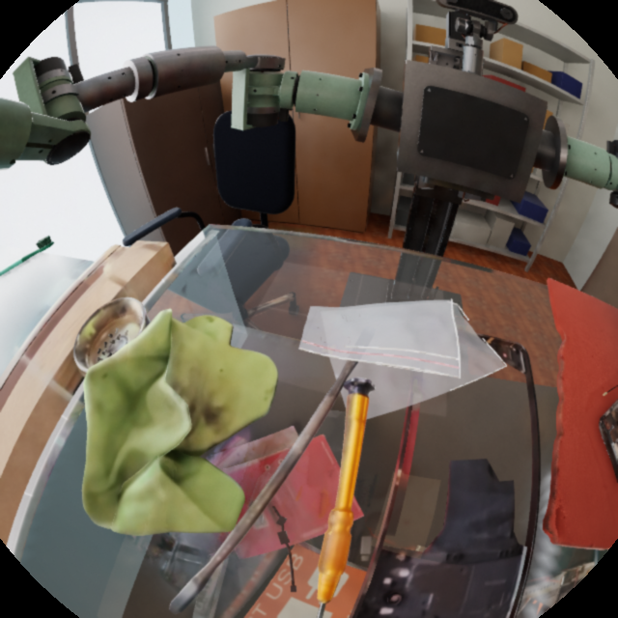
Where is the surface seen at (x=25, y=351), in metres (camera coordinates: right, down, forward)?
(-0.197, 0.030, 0.106)

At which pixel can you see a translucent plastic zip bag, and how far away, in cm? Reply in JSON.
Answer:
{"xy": [448, 358], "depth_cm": 10.8}

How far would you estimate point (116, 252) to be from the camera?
0.175 m

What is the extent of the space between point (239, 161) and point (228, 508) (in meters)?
1.203

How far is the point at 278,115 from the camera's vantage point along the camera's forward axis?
1.464 feet

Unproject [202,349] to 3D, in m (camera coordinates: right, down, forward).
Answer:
(-0.054, 0.020, 0.127)

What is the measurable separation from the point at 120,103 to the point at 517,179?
5.383 feet

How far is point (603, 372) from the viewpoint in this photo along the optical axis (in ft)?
0.318

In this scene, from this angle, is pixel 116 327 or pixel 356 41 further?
pixel 356 41

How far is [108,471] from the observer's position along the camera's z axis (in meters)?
0.065

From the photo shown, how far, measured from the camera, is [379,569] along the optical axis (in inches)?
2.40

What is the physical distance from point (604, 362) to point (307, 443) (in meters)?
0.215

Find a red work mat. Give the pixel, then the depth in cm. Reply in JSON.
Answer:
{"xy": [580, 368], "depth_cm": 10.3}

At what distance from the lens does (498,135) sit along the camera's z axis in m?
0.313

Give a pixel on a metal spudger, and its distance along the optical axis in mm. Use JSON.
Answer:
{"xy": [267, 492], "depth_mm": 82}

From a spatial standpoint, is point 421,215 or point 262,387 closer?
point 262,387

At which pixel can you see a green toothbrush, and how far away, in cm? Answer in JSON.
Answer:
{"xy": [41, 243], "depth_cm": 20.4}

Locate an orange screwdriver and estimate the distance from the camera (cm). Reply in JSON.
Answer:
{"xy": [360, 392], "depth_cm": 10.6}

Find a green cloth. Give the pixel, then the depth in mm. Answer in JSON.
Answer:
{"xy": [159, 431], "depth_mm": 85}

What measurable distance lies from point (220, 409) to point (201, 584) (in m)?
0.078

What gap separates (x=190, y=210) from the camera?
5.328ft

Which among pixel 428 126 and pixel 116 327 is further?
pixel 428 126

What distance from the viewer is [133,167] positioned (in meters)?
1.104
